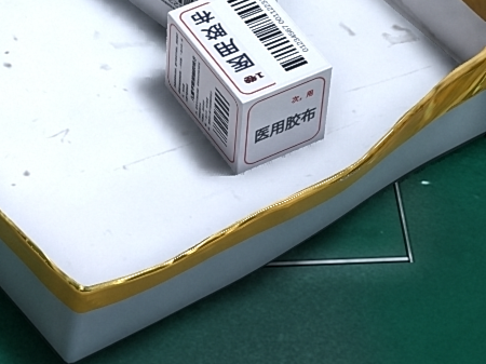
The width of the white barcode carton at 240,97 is 6 centimetres.
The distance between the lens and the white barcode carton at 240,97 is 73 centimetres.
